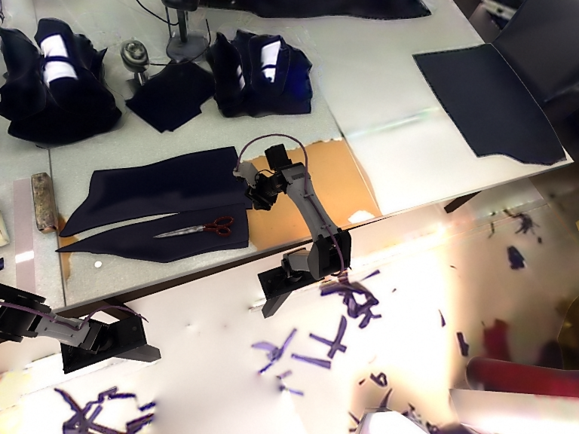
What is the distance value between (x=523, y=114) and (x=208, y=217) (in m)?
1.760

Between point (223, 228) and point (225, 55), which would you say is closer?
point (223, 228)

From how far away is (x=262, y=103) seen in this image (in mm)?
1471

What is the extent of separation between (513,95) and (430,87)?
0.503 meters

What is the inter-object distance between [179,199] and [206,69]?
687 mm

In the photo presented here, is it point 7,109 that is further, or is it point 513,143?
point 513,143

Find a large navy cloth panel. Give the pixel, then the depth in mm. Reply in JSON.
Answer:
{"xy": [161, 178], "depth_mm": 1261}

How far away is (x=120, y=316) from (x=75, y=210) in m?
0.669

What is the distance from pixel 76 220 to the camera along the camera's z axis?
1.141 metres

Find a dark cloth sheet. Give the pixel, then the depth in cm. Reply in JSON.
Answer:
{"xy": [485, 117], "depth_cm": 173.5}

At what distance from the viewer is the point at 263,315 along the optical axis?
6.169ft

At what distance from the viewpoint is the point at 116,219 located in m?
1.166

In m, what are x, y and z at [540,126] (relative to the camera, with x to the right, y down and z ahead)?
(1.344, -0.487, 1.781)

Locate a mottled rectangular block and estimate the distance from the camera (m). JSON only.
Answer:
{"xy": [43, 217], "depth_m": 1.097}

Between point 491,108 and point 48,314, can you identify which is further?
point 491,108

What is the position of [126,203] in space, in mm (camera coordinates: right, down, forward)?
(-588, -48, 1196)

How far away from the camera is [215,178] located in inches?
51.18

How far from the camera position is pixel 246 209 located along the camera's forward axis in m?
1.277

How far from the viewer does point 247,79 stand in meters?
1.501

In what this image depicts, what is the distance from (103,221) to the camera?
1.155 metres
